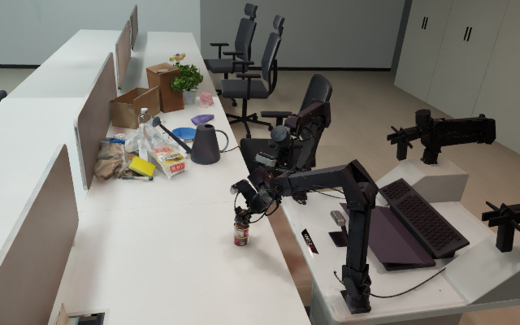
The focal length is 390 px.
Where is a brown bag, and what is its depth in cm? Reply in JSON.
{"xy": [100, 171], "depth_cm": 166.9}
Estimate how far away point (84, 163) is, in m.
1.520
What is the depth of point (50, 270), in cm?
105.4
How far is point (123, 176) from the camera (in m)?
1.718
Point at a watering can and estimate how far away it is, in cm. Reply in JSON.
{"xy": [204, 155], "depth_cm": 187.8}
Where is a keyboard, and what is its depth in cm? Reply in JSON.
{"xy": [418, 222], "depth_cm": 144.8}
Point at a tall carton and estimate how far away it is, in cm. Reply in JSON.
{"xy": [153, 73], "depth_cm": 242.6}
